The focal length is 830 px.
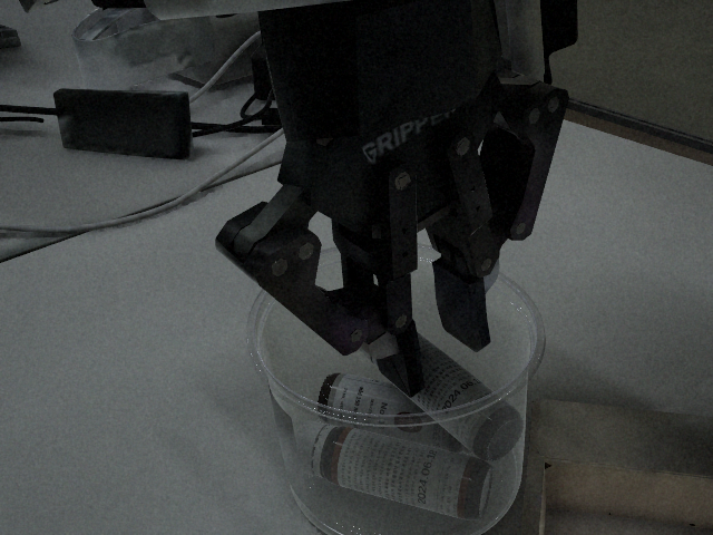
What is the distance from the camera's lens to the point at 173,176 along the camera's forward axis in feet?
2.056

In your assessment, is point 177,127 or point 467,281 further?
point 177,127

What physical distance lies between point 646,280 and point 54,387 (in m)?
0.323

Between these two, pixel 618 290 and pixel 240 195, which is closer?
pixel 618 290

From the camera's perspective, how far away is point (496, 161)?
0.314 m

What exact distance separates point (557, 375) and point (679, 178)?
0.244m

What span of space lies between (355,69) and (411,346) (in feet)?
0.397

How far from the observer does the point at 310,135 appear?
0.790 feet

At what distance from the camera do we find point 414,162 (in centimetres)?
26.7

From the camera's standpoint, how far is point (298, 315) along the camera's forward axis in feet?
0.859

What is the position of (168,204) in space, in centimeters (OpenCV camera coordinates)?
(-13.0, -4.4, 57.5)

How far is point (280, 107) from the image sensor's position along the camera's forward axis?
249 mm

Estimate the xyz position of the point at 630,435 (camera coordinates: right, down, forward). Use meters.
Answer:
(0.106, 0.065, 0.321)

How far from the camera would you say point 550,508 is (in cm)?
32.5

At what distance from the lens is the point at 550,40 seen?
1.633 m

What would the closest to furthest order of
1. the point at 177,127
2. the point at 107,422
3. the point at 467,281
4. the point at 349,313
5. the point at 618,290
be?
the point at 349,313
the point at 467,281
the point at 107,422
the point at 618,290
the point at 177,127

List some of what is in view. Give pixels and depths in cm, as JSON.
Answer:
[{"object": "hub", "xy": [155, 126], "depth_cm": 64.4}]

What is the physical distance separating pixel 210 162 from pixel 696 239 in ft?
1.174
